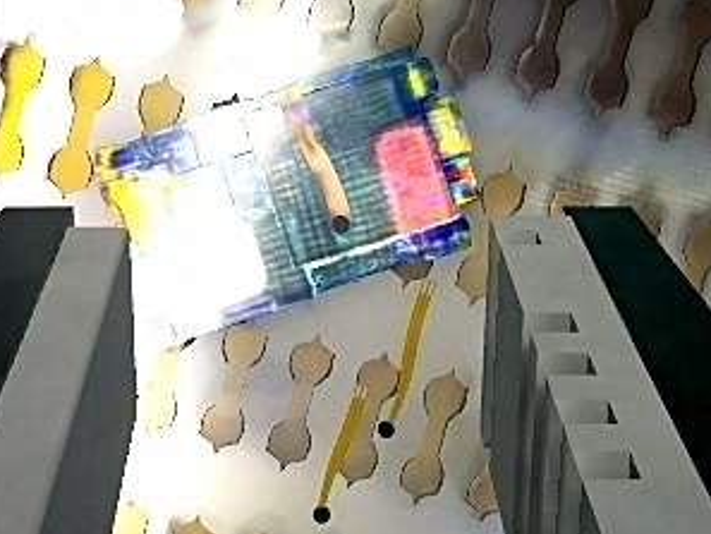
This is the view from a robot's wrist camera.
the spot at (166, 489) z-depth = 33 cm
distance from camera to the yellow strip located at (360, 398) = 33 cm
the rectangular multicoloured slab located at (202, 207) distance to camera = 32 cm
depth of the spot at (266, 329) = 33 cm
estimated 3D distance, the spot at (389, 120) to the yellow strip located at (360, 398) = 6 cm
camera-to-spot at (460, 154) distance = 32 cm
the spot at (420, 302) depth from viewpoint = 33 cm
